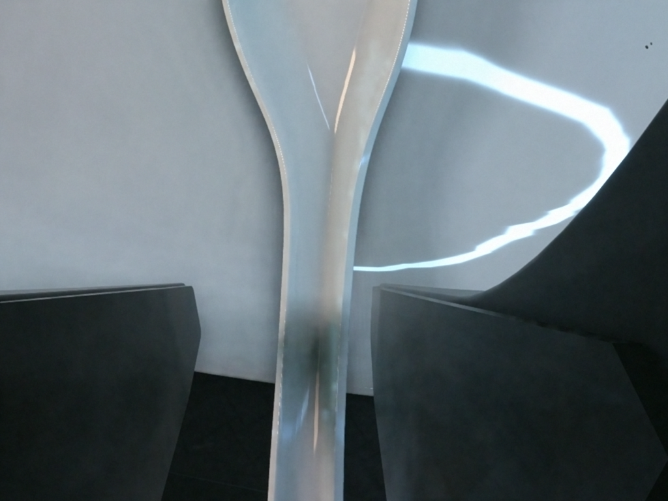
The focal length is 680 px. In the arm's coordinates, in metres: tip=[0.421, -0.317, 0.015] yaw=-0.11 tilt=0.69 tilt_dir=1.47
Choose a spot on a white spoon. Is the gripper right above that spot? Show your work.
White spoon: pixel (351, 58)
Going straight down, the gripper lands at: (289, 299)
Error right in the image: about 0.012 m
Error up in the image: about 0.048 m
Image right, in the arm's axes = (cos(yaw), sin(yaw)) = (cos(-0.11), sin(-0.11)) = (0.994, -0.110)
Image up, in the arm's axes = (-sin(yaw), cos(yaw)) = (0.110, 0.994)
Move = error right * image right + error up * image up = 0.012 * (0.994, -0.110) + 0.048 * (0.110, 0.994) = (0.017, 0.046) m
New position = tip + move = (0.421, -0.317) + (0.017, 0.046) = (0.438, -0.271) m
Distance to move = sqrt(0.017^2 + 0.046^2) = 0.049 m
Lined up (within 0.02 m)? 0.049 >= 0.02, so no
